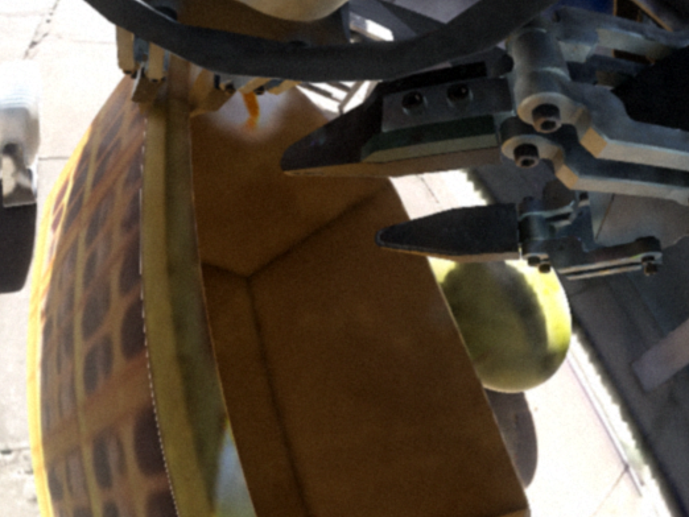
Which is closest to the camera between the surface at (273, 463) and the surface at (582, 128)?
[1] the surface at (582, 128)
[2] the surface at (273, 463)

1

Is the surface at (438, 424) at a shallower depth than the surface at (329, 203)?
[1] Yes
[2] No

1

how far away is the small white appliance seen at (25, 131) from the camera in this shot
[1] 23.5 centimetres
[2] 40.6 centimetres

2

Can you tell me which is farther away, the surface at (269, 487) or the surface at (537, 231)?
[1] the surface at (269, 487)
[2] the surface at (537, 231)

1

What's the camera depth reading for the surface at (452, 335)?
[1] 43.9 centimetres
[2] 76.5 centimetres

1

